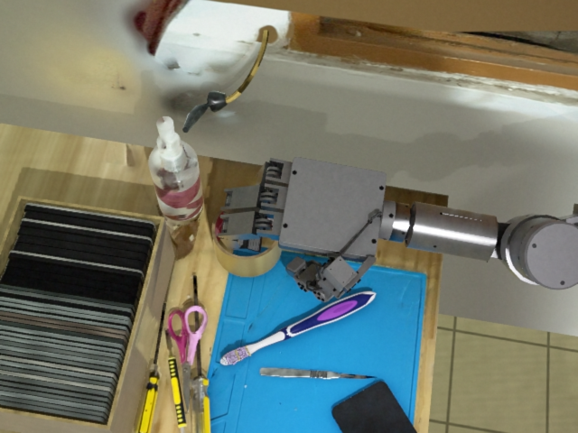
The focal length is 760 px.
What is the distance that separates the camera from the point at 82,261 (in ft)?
2.711

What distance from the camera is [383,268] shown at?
93.4cm

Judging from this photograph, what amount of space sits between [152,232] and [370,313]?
0.274 metres

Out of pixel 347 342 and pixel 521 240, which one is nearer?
pixel 521 240

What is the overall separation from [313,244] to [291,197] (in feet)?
0.184

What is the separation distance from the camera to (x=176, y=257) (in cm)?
93.6

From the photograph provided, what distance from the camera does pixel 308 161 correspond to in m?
0.812

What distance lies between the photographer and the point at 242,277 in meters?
0.925

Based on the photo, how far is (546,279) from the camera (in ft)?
2.377

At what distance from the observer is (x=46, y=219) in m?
0.843

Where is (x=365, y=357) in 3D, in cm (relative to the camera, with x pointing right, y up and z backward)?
(8.8, -16.3, -88.1)

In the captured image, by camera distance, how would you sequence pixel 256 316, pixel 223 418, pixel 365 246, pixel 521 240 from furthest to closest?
pixel 256 316 → pixel 223 418 → pixel 365 246 → pixel 521 240

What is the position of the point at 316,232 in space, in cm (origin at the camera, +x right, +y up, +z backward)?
(2.9, -1.6, -79.4)

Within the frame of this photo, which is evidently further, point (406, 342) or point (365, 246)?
point (406, 342)

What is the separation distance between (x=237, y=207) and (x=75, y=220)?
18.1cm

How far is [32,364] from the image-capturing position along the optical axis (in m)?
0.772

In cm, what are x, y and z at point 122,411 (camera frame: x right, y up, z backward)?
(-17.0, -20.0, -78.0)

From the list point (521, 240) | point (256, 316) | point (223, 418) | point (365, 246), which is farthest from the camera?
point (256, 316)

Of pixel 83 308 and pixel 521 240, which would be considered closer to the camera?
pixel 521 240

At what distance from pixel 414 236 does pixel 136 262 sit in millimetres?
298

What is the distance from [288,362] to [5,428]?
316 mm

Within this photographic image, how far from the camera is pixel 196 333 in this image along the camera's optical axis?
0.874 m

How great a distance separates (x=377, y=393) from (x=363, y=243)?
0.183 meters
